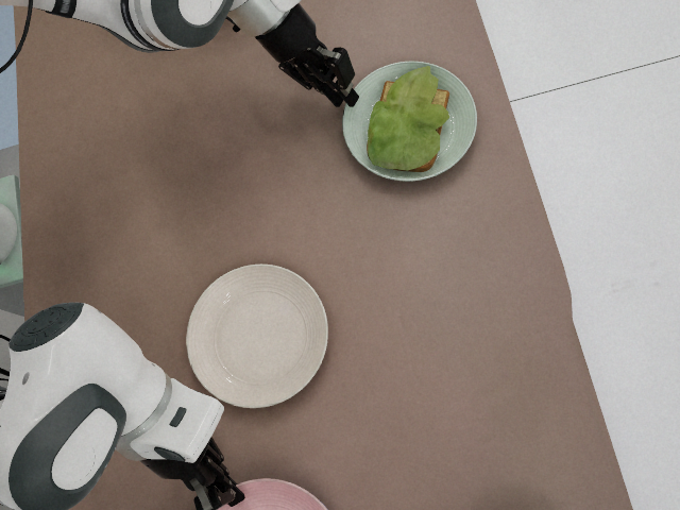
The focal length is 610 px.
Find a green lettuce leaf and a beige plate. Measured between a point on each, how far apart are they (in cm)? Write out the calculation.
Green lettuce leaf: at (390, 128), depth ≈ 90.1 cm
Beige plate: at (285, 336), depth ≈ 86.3 cm
Difference in the image plane ≈ 33.7 cm
Depth difference = 90.1 − 86.3 = 3.8 cm
Total distance = √(difference in the image plane² + depth difference²) = √(33.7² + 3.8²) = 33.9 cm
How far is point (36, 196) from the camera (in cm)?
98.1
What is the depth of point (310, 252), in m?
0.900
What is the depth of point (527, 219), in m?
0.877
